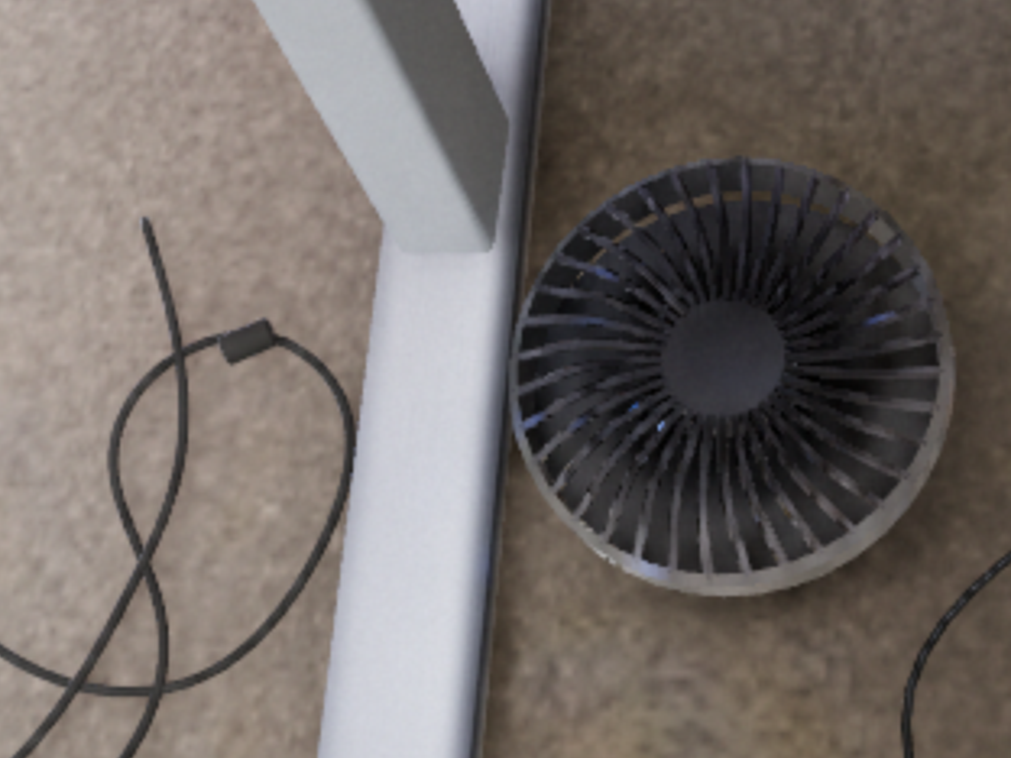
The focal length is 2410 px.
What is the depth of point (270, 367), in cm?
122.8
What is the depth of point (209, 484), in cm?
120.2
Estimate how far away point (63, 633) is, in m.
1.173
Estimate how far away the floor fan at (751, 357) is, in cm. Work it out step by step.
Actual size ≈ 20.9 cm
Opposite edges: (575, 534), (892, 217)
Size in the image = √((892 − 575)² + (534 − 217)²) = 448 px
Distance = focal length × actual size / size in the image = 2410 × 20.9 / 448 = 112.4 cm
